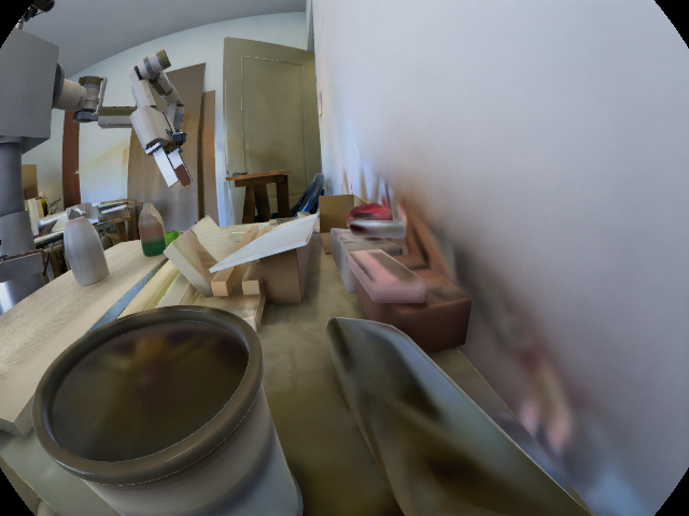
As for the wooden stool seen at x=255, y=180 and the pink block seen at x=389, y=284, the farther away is the wooden stool.
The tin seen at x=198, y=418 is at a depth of 51mm.
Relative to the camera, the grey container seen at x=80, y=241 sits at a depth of 289mm.
